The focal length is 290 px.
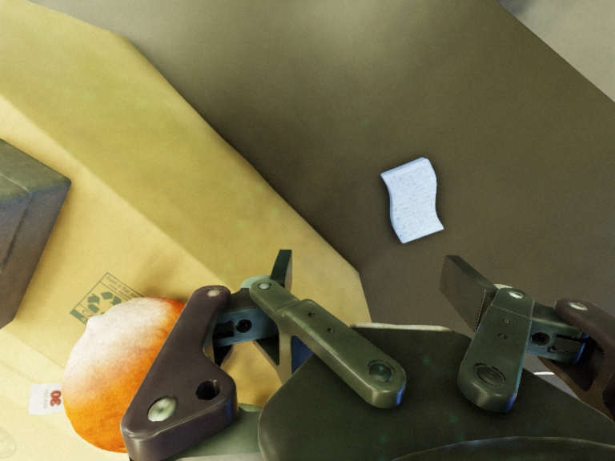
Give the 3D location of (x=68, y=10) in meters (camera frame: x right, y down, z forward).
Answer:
(-0.297, -0.274, 0.356)

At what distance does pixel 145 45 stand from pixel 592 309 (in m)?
0.487

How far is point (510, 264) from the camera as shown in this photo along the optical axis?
0.466m

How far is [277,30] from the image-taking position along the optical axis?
35.7 centimetres

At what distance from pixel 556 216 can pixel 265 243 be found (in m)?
0.447

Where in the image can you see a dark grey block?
(35, 220)

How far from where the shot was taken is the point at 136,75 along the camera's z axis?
31.6 cm

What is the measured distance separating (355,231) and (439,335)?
36.4 cm

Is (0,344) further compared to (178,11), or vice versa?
(178,11)

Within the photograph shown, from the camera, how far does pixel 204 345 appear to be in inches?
3.28

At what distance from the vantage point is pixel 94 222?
0.579 ft

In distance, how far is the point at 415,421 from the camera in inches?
2.50

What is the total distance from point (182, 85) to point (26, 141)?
26.5 cm

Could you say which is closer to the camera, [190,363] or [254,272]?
[190,363]

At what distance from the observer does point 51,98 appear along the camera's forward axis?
18.2cm

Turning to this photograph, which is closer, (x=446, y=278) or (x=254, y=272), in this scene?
(x=446, y=278)

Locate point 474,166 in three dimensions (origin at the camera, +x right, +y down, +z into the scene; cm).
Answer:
(23.9, -9.1, 41.1)

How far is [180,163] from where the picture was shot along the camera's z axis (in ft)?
0.842
